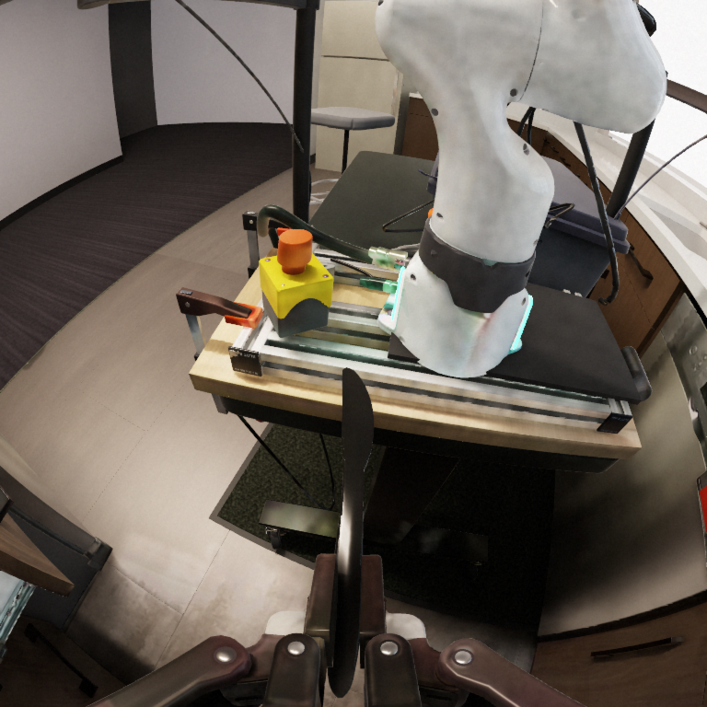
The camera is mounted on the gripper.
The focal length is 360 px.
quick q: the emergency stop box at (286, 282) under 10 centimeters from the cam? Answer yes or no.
No
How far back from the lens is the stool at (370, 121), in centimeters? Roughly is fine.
163 centimeters
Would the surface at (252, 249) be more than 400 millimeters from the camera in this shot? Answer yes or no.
Yes
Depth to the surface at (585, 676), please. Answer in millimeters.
415 millimeters
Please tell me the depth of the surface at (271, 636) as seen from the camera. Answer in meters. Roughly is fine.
0.08 meters
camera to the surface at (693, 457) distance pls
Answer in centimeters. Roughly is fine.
43 centimeters
